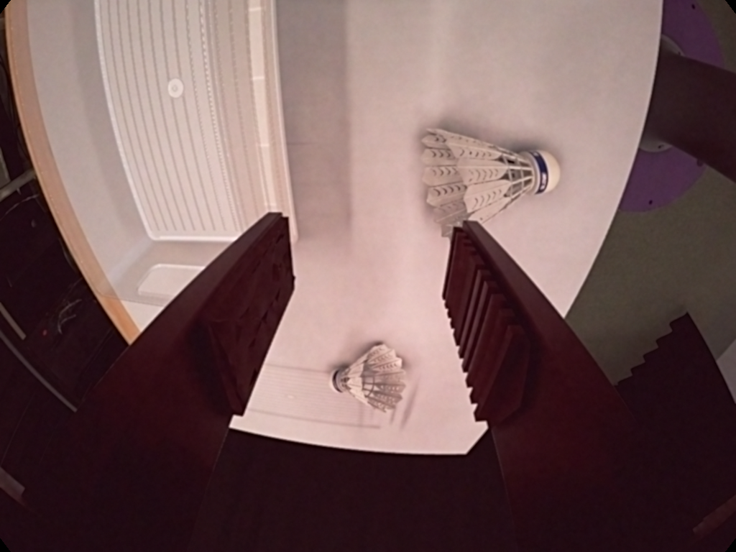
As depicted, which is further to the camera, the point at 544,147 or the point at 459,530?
the point at 459,530

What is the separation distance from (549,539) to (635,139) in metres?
0.231

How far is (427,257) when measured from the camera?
0.221m

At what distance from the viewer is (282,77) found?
0.148 metres

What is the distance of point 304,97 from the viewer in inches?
6.14

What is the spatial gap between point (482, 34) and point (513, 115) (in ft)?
0.165

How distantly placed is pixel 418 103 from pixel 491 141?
0.048m

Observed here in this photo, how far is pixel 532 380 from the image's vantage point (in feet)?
0.116

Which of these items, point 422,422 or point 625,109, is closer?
point 625,109

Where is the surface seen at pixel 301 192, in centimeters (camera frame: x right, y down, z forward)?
(-4.4, -5.5, 19.7)

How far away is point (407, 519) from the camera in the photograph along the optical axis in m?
1.054

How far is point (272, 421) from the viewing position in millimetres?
458

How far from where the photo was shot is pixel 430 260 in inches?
8.76

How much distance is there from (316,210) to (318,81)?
8.6 centimetres

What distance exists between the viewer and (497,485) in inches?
46.71

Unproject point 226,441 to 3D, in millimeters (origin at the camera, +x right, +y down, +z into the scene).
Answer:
(-677, 794, 1241)

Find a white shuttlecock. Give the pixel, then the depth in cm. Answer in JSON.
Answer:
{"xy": [546, 172], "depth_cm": 14.4}
